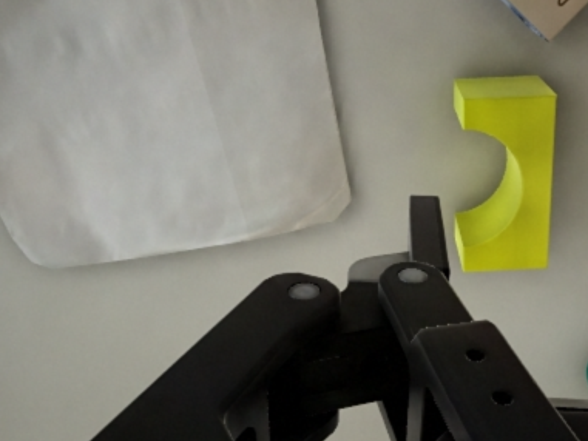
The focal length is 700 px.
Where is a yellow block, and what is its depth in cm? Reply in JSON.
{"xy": [527, 204], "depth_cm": 22.9}
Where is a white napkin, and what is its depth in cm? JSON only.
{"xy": [111, 127], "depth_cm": 24.0}
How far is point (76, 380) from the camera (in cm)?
28.6
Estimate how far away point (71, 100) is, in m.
0.236
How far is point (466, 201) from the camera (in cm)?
26.0
